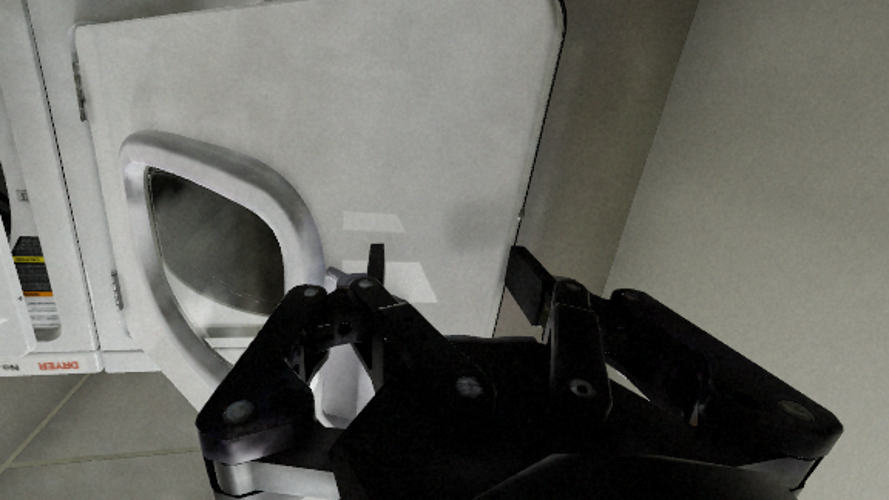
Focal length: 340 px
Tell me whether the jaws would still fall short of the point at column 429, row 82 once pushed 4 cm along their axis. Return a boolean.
false
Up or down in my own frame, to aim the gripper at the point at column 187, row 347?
down
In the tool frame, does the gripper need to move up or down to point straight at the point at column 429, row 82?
up
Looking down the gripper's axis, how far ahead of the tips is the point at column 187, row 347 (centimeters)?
17.2 cm
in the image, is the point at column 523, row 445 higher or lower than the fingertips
lower
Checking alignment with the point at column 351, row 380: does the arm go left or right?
left
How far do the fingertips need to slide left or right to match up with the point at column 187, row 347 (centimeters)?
left: 26.4 cm
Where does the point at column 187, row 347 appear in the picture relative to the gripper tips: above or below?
below
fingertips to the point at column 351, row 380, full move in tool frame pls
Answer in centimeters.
left: 5.7 cm; down: 12.0 cm; forward: 4.0 cm
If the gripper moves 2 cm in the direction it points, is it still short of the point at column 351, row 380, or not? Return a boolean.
true
